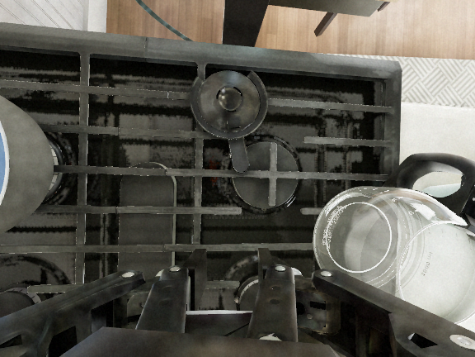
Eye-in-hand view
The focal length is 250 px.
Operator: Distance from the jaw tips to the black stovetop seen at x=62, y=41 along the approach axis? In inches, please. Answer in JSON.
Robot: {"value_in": 6.0}
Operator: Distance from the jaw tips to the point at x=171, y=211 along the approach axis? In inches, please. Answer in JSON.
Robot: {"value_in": 6.8}
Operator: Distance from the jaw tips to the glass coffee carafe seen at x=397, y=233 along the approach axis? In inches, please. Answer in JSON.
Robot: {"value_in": 3.0}
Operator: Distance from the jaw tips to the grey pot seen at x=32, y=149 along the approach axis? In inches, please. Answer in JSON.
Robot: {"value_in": 3.8}
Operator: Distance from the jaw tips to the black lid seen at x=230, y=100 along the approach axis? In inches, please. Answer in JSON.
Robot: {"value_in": 7.0}
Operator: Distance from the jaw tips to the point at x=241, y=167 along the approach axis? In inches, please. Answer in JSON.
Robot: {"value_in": 6.8}
